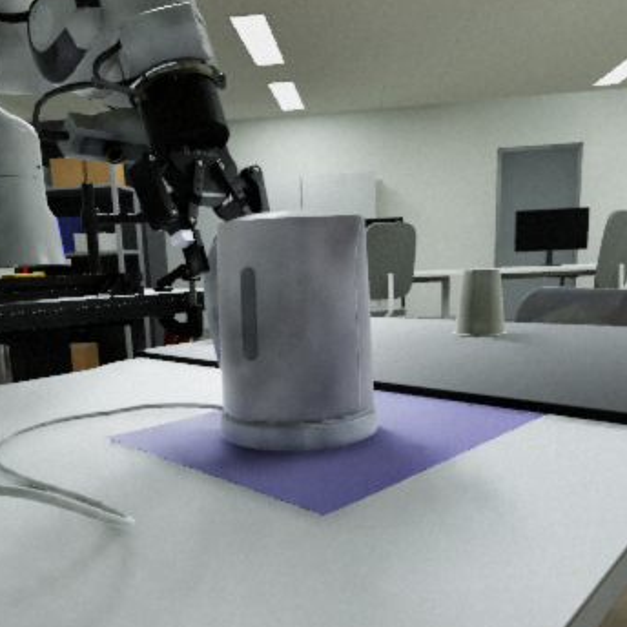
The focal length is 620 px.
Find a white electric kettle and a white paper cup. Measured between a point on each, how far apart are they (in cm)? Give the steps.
White electric kettle: pixel (307, 359), depth ~ 47.5 cm
White paper cup: pixel (474, 319), depth ~ 101.6 cm
Difference in the image plane ~ 31.0 cm
Depth difference = 101.6 - 47.5 = 54.1 cm
Straight-line distance = sqrt(difference in the image plane**2 + depth difference**2) = sqrt(31.0**2 + 54.1**2) = 62.4 cm
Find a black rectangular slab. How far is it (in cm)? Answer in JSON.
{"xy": [531, 359], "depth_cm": 78.4}
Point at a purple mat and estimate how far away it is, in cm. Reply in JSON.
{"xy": [412, 451], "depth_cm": 47.8}
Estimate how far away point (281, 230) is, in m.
0.46
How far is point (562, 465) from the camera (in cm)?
43.3
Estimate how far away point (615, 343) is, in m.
0.88
